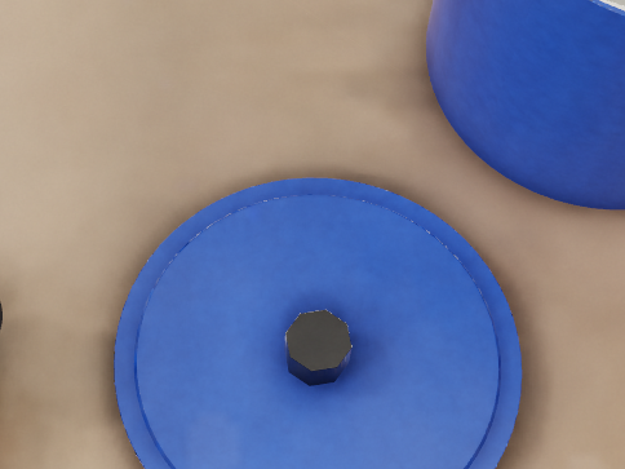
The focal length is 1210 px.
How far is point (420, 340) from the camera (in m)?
0.481
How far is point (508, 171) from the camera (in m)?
0.517
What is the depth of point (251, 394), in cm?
47.5
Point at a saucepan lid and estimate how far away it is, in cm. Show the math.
Position in the image: (362, 315)
Edges: (113, 370), (521, 370)
Size in the image = 521 - 113 = 408 px
Real size ≈ 16.1 cm
Distance = focal length * real size / size in the image = 1210 * 16.1 / 408 = 47.7 cm
